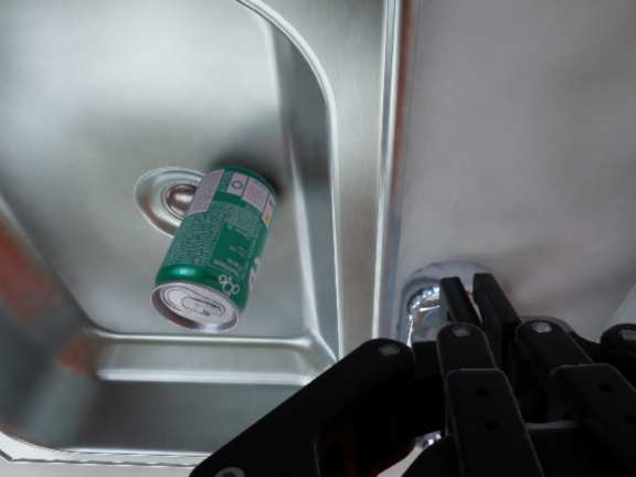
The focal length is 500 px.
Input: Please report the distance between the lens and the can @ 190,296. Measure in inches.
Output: About 11.8 inches.
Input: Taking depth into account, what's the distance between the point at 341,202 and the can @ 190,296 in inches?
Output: About 5.0 inches.
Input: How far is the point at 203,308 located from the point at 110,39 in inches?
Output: About 6.4 inches.
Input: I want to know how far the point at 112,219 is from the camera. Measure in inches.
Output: About 16.0 inches.
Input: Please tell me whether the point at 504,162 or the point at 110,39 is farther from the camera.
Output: The point at 110,39.
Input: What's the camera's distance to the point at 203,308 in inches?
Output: About 12.2 inches.
